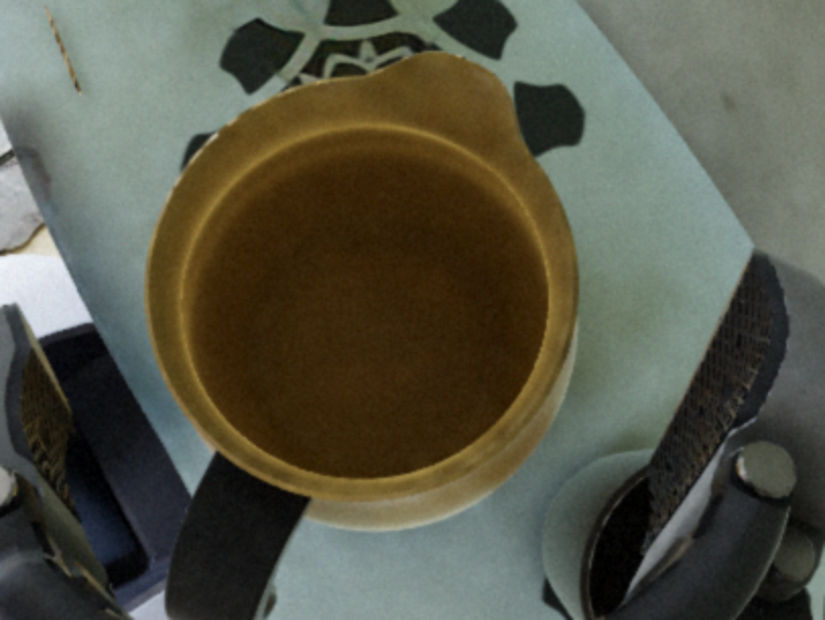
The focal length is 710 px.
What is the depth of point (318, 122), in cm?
17.5
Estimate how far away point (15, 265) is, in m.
0.73
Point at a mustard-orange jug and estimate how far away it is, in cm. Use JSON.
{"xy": [348, 356], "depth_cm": 27.0}
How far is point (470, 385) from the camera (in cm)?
26.6
